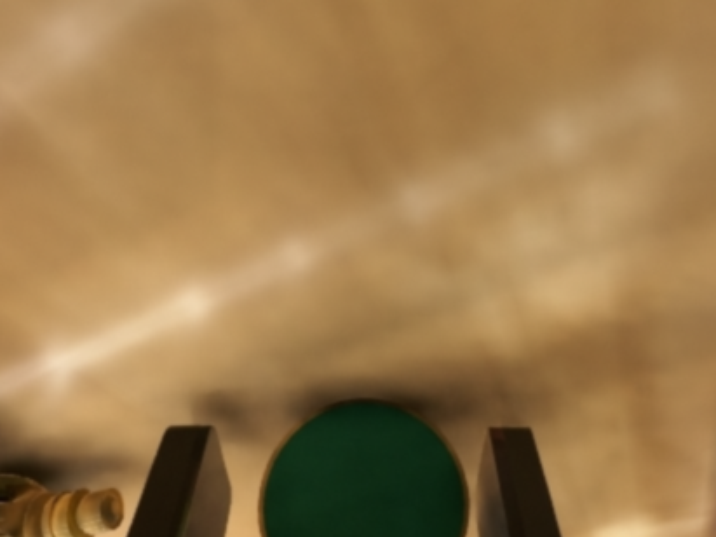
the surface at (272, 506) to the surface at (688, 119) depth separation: 30 mm
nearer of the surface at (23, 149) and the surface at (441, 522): The surface at (23, 149)
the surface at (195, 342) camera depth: 87 mm
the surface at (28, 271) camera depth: 75 mm
